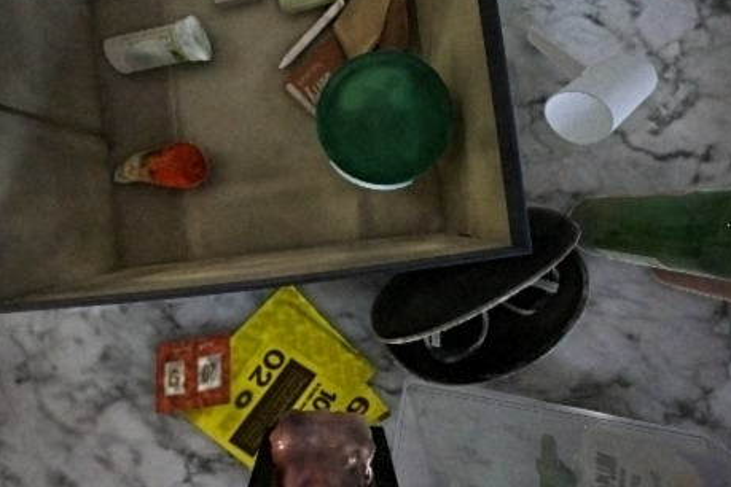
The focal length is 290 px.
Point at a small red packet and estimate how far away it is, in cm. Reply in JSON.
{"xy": [183, 385], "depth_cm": 26.2}
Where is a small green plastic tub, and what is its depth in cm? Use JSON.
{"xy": [389, 115], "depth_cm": 19.0}
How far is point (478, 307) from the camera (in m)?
0.170
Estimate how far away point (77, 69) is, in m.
0.254
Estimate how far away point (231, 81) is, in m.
0.267
